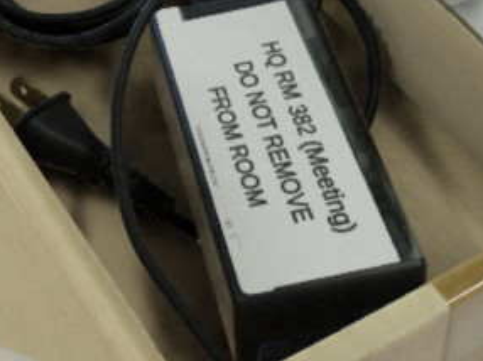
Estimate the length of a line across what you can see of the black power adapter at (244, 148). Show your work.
Actual size ≈ 5.0 cm
Edges: (180, 176), (356, 101)
Apparent size = √((356 - 180)² + (176 - 101)²) = 191 px
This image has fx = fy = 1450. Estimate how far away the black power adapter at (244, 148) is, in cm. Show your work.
Depth = focal length × actual size / apparent size = 1450 × 5.0 / 191 = 38.0 cm
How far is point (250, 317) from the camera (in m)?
0.339
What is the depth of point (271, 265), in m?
0.341
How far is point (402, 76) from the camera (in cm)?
42.5
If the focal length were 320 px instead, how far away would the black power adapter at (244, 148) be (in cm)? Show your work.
Depth = focal length × actual size / apparent size = 320 × 5.0 / 191 = 8.4 cm
